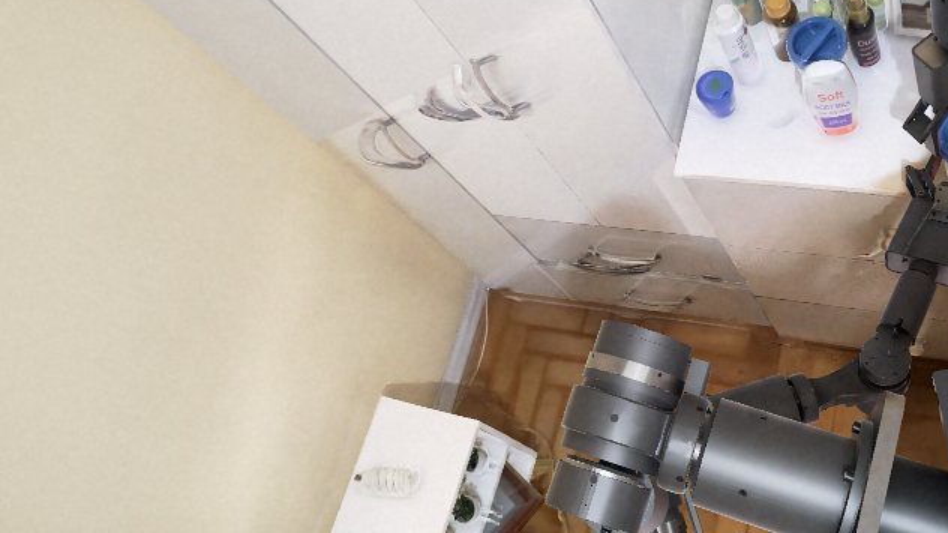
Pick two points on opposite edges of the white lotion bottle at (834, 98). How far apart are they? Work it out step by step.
Real span ~ 7.6 cm
Endpoints: (804, 98), (859, 98)
Apparent span = 859 - 804 = 55 px
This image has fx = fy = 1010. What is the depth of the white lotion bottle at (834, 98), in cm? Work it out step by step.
Distance = focal length * real span / apparent span = 1010 * 7.6 / 55 = 139.6 cm
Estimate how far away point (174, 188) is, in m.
1.747
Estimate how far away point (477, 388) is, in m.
2.627
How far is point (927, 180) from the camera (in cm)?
133.0
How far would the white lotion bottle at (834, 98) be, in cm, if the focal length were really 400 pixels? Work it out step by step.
Distance = focal length * real span / apparent span = 400 * 7.6 / 55 = 55.3 cm
